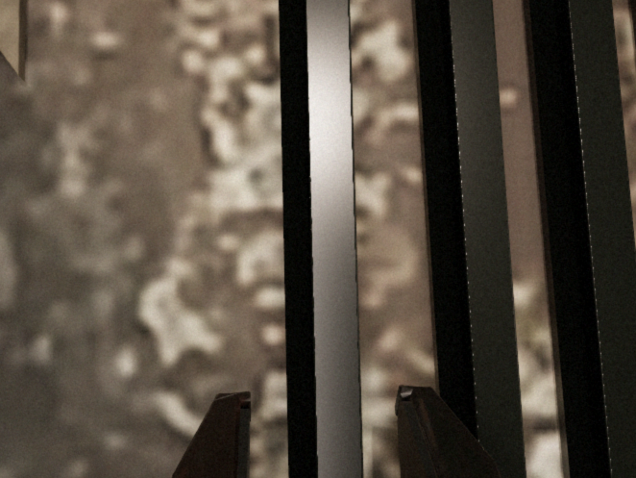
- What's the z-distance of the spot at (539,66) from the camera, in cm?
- 14.9 cm
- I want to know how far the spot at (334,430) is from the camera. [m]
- 0.134 m
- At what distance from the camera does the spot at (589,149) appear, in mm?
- 141 mm
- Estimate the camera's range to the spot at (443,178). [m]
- 0.146 m
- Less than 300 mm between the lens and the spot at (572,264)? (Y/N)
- Y
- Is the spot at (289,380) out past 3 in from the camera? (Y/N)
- Y
